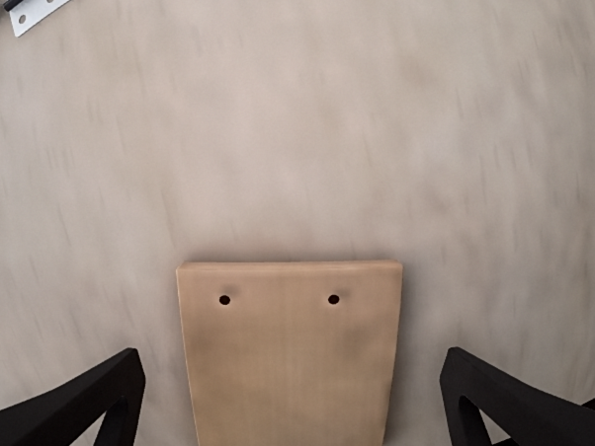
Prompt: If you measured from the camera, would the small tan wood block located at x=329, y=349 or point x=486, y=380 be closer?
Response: Point x=486, y=380, I think.

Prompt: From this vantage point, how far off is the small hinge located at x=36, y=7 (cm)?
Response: The depth is 10 centimeters.

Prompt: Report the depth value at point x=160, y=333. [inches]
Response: Estimated at 5 inches.

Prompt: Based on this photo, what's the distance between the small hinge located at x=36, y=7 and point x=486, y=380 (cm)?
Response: The distance is about 18 centimeters.

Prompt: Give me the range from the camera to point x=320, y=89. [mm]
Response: About 108 millimeters from the camera.

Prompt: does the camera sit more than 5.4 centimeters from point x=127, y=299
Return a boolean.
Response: True

